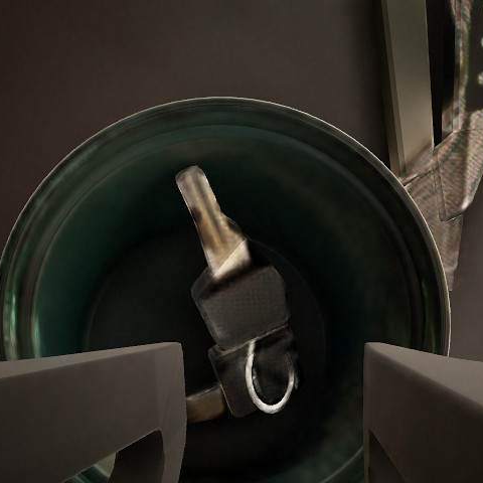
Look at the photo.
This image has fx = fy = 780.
end effector line-up move for the spot at [112, 213] (cm) = left by 3.6; up by 1.1
fingertip-to-black headed keys lateral offset (cm) = left by 1.4
gripper-closest of the spot at [456, 187] and the spot at [37, 298] = spot at [37, 298]
